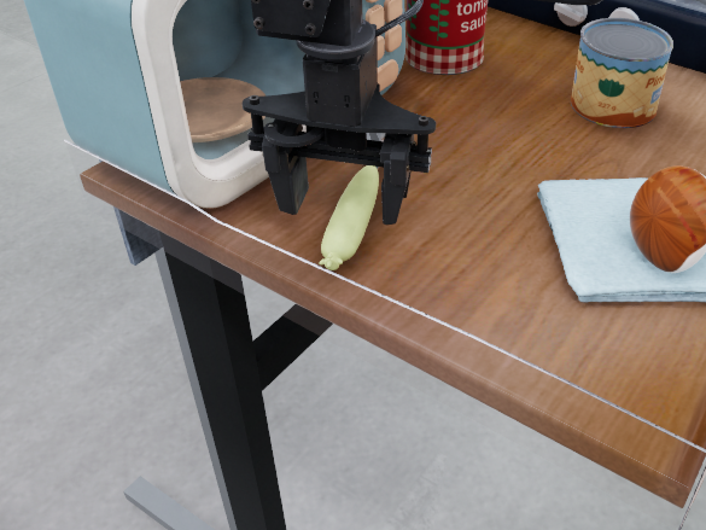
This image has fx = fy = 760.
Q1. Could you check if the spot at (313, 4) is closer to the camera than 200 mm?
A1. No

Q2. How far away from the viewer does the spoon seen at (353, 220) sit?
A2. 447 mm

Q3. Give the depth of the spot at (660, 181) relative to the camera.
A3. 402 mm

Q4. Which one is more distant from the lens: the spot at (227, 161) or the spot at (80, 19)?
A4. The spot at (227, 161)

